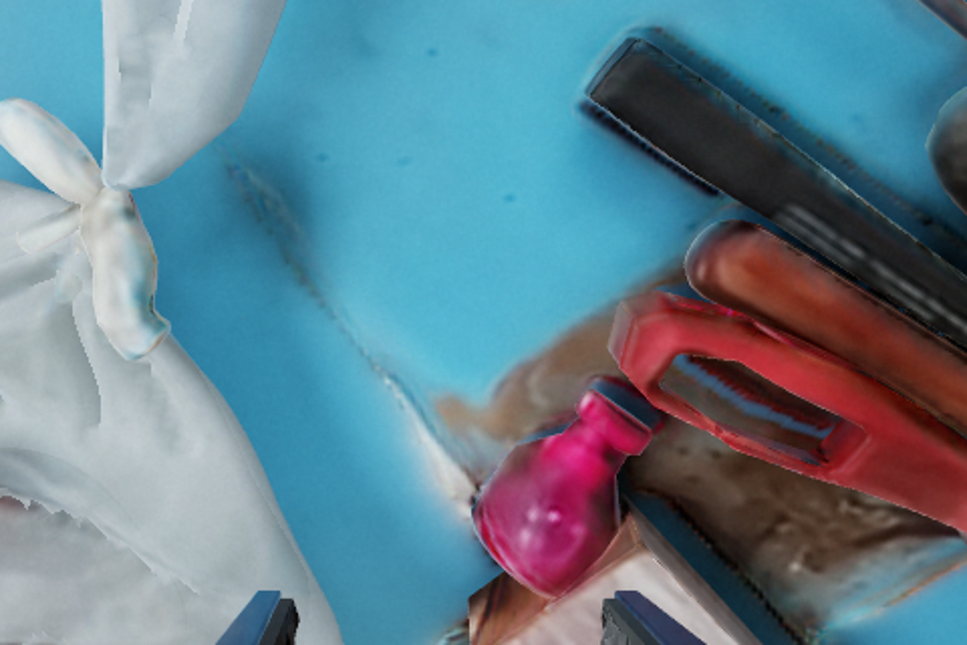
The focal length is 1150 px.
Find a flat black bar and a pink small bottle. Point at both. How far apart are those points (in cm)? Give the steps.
Flat black bar: at (623, 89), depth ≈ 22.8 cm
Pink small bottle: at (540, 490), depth ≈ 25.9 cm
Offset in the image plane ≈ 8.5 cm
Depth offset = 25.9 − 22.8 = 3.1 cm
Straight-line distance = √(offset in the image plane² + depth offset²) = √(8.5² + 3.1²) = 9.0 cm
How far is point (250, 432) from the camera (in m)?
0.277
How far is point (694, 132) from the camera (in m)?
0.230
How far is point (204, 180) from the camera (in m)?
0.251
